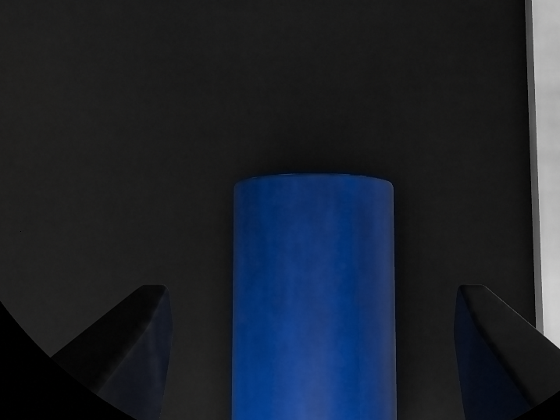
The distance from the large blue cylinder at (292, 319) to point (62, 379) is 125 mm.
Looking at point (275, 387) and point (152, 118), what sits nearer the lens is point (275, 387).
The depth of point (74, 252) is 178 mm.
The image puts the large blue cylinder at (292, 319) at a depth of 140 mm.
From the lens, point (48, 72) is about 182 mm away.
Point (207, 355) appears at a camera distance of 174 mm.
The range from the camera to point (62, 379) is 17 mm.
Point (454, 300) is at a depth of 171 mm.
